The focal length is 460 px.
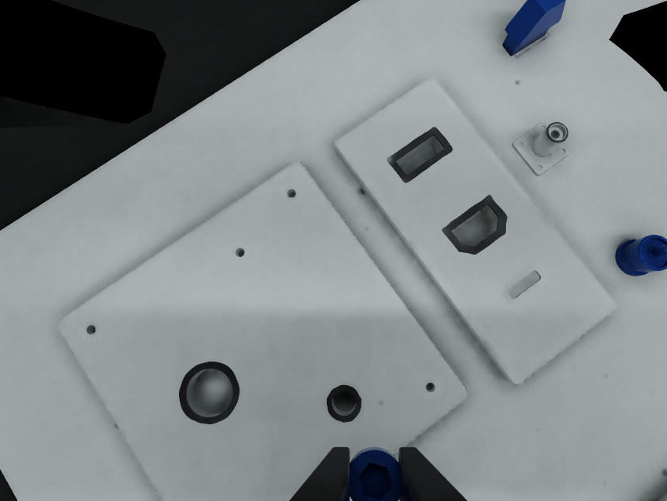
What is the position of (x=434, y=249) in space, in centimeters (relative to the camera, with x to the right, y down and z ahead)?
(3.9, 0.0, 17.4)

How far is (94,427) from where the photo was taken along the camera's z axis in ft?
0.585

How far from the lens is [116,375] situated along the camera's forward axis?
0.565 feet

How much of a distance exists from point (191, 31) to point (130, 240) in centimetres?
10.1

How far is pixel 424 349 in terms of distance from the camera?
0.168 meters

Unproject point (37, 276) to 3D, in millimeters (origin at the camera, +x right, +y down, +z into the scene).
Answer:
(-118, 10, 189)

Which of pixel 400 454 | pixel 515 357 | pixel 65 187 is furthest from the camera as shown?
pixel 65 187

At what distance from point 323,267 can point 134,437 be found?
0.297 ft

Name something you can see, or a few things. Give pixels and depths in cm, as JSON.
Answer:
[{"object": "small blue block", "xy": [539, 23], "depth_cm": 17.5}, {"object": "small blue cylinder", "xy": [631, 263], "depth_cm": 17.1}]

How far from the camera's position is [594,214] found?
18.1 cm

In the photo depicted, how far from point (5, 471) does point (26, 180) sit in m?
0.117

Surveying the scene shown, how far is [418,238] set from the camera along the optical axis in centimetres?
17.5

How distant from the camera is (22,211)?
8.02 inches

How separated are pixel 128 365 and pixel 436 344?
11.6cm

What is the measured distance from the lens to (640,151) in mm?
185

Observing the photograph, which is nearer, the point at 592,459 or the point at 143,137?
the point at 592,459

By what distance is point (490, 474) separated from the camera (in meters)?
0.167
